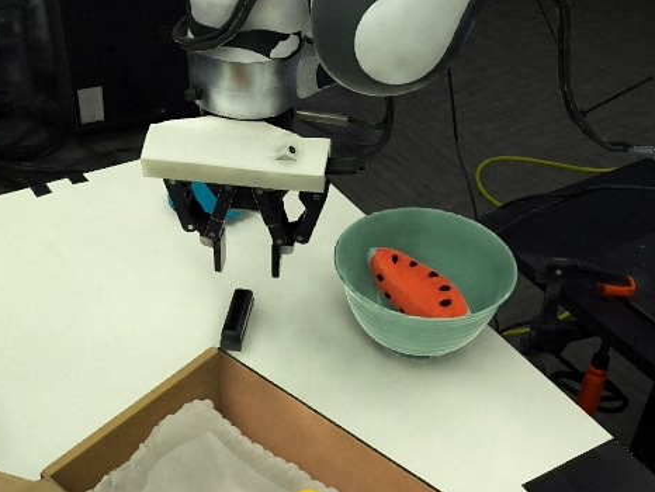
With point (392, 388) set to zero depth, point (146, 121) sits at 72.9 in.
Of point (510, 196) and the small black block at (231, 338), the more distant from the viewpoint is point (510, 196).
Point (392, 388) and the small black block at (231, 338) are 6.1 in apart.
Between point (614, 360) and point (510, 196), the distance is 25.7 in.
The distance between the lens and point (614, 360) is 78.8 in.
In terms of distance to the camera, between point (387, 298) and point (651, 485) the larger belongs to point (387, 298).
